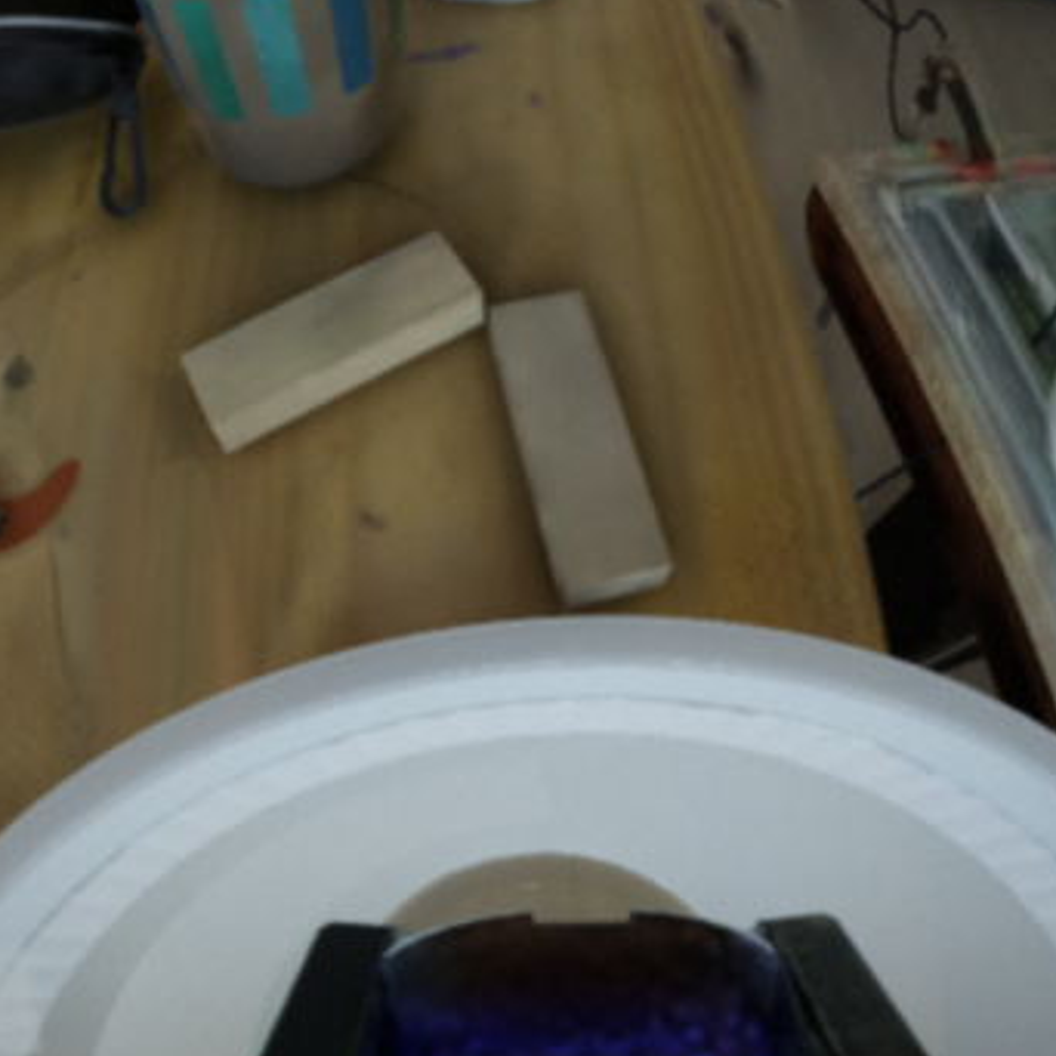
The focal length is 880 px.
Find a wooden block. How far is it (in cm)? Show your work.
Position in the image: (563, 415)
Edges: (521, 460), (629, 431)
Apparent span = sqrt((629 - 521)**2 + (460 - 431)**2) = 112 px
Actual span ~ 2.6 cm
Distance = focal length * actual span / apparent span = 880 * 2.6 / 112 = 20.4 cm
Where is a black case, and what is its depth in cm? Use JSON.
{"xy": [38, 1], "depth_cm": 28.0}
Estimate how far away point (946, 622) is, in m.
0.64
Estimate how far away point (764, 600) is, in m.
0.20
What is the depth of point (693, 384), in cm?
22.6
